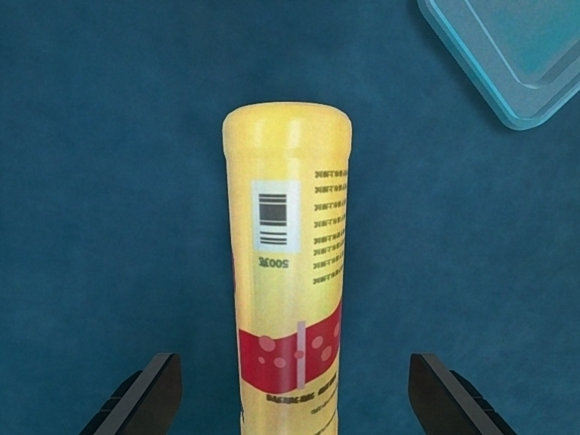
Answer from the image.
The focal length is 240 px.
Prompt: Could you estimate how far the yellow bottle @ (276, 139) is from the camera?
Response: 3.4 inches.

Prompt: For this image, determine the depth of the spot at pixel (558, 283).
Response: 7.2 inches.

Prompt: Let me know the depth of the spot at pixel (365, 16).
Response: 5.3 inches.

